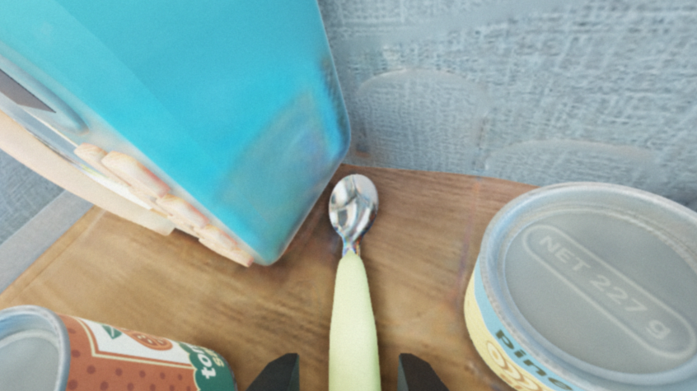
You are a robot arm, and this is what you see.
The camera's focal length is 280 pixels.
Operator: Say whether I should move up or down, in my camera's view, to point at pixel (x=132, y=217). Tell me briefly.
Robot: Move the hand up.
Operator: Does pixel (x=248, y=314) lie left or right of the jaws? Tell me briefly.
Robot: Left!
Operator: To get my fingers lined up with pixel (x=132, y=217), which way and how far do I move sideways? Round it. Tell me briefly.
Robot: About 12 centimetres to the left.
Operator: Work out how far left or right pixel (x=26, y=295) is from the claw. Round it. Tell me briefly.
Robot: Just about 24 centimetres to the left.
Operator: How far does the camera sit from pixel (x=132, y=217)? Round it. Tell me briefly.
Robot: 15 centimetres.
